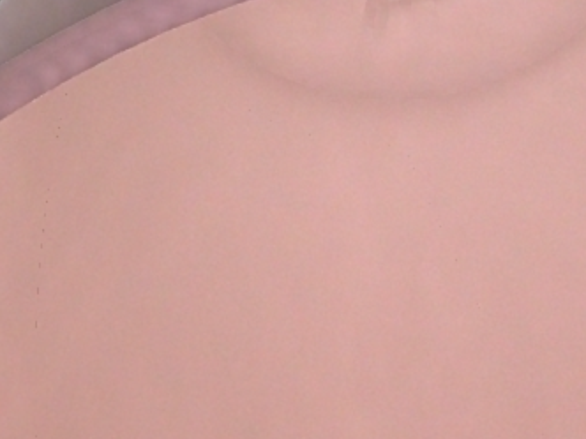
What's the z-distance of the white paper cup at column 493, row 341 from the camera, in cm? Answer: 14.3 cm
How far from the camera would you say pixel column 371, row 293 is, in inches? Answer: 6.0 in
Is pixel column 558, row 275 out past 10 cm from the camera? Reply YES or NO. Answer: YES
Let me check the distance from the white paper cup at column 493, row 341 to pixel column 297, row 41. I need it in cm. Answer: 4.3 cm
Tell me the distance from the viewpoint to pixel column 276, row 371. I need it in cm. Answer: 14.3 cm
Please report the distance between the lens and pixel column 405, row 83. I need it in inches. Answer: 6.7 in
